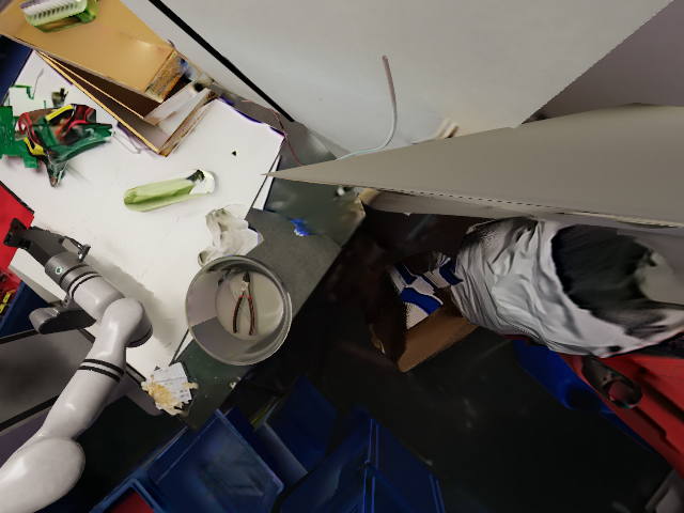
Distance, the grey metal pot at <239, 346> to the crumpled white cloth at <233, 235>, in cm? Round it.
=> 21 cm
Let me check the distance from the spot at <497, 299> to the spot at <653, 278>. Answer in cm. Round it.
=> 26 cm
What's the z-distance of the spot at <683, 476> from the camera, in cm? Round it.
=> 86 cm
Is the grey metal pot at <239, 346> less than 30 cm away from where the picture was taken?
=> no
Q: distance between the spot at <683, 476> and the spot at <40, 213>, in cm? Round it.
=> 167 cm
